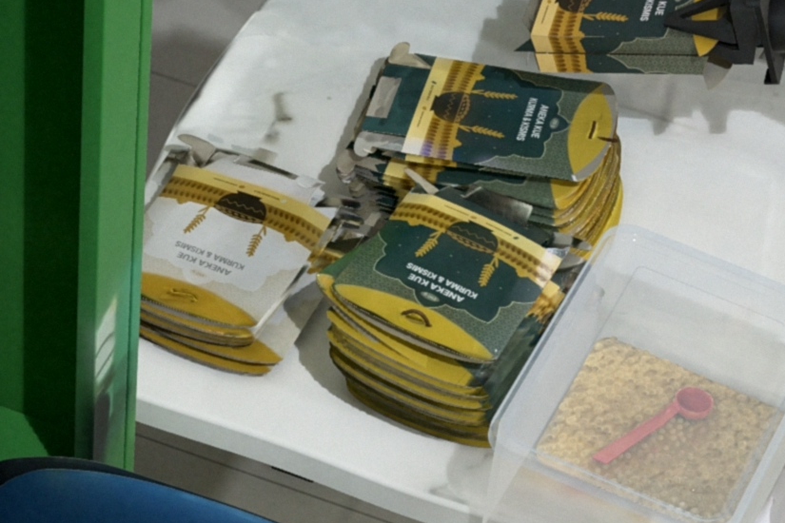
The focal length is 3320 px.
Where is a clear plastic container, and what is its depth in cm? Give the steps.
Position in the image: (658, 352)
Endpoints: (550, 322), (781, 438)
Span in pixels = √((781 - 550)² + (438 - 322)²) = 258 px
True span ≈ 22.1 cm
Distance from the camera = focal length × true span / span in pixels = 3320 × 22.1 / 258 = 284.4 cm
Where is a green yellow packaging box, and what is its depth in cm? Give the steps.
Position in the image: (459, 295)
Endpoints: (385, 223), (527, 311)
Span in pixels = √((527 - 385)² + (311 - 223)²) = 167 px
True span ≈ 15.4 cm
Distance from the camera = focal length × true span / span in pixels = 3320 × 15.4 / 167 = 306.2 cm
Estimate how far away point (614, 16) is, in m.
2.997
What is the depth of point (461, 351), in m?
2.812
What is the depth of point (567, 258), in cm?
296.7
